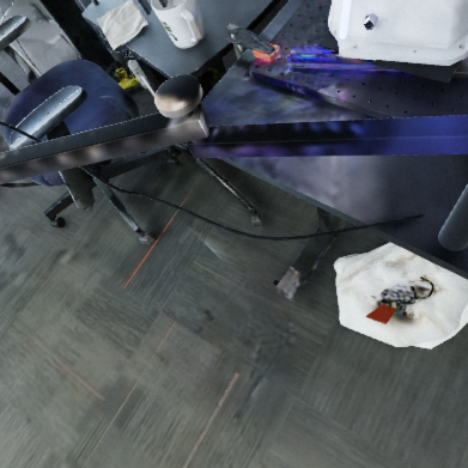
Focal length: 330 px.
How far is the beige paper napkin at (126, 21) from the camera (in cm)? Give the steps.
Actual size ≈ 10.4 cm
Endpoints: (105, 34), (140, 13)
Size in pixels = √((140 - 105)² + (34 - 13)²) = 41 px
Depth = focal length × actual size / size in pixels = 330 × 10.4 / 41 = 83.7 cm
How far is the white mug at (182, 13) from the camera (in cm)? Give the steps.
Actual size ≈ 8.4 cm
Endpoints: (160, 20), (199, 9)
Size in pixels = √((199 - 160)² + (20 - 9)²) = 41 px
Depth = focal length × actual size / size in pixels = 330 × 8.4 / 41 = 67.6 cm
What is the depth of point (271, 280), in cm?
124.3
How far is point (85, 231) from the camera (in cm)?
154.8
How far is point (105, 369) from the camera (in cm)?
126.2
